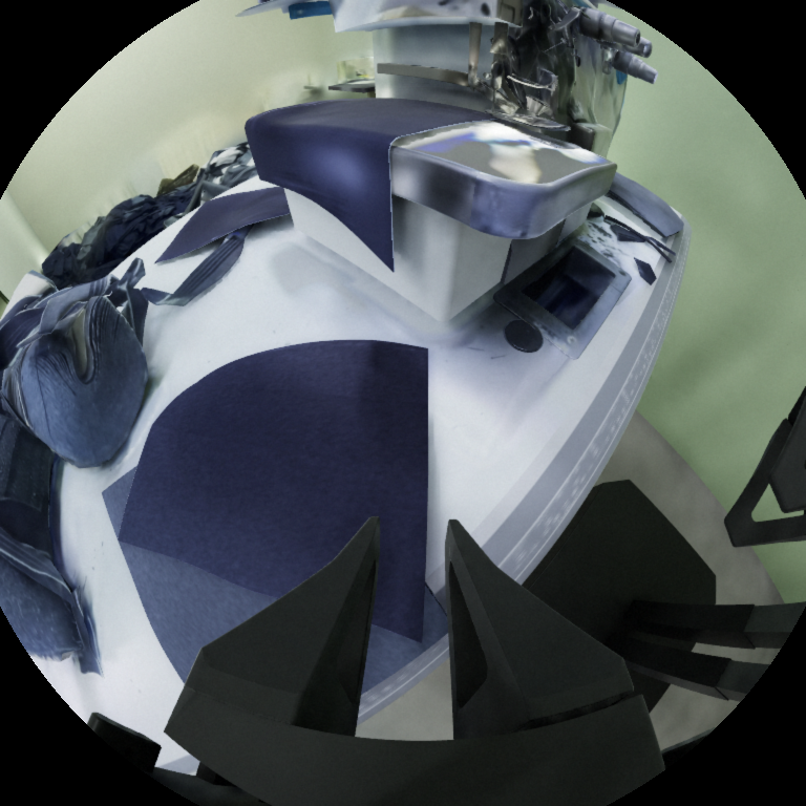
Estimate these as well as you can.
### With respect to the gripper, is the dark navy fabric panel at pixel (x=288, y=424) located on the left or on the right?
It's left for the dark navy fabric panel at pixel (x=288, y=424).

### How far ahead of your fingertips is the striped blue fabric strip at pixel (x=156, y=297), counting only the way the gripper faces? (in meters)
Around 0.124 meters forward.

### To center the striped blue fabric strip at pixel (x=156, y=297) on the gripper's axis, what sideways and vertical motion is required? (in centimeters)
The alignment correction needed for the striped blue fabric strip at pixel (x=156, y=297) in the end effector's frame is 21.4 centimeters to the left and 9.0 centimeters up.

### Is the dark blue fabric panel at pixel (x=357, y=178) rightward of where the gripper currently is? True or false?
false

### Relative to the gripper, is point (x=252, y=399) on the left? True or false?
true

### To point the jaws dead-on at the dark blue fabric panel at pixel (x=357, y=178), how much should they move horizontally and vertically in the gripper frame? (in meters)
To line the gripper up with the dark blue fabric panel at pixel (x=357, y=178) in its own frame, it should move 0.026 meters to the left and 0.130 meters up.

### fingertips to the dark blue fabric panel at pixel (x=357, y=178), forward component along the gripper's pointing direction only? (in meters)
0.060 meters or so.

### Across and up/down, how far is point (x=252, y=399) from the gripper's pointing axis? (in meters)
Aligning the claw with point (x=252, y=399) in the gripper's frame takes 0.091 meters to the left and 0.022 meters up.

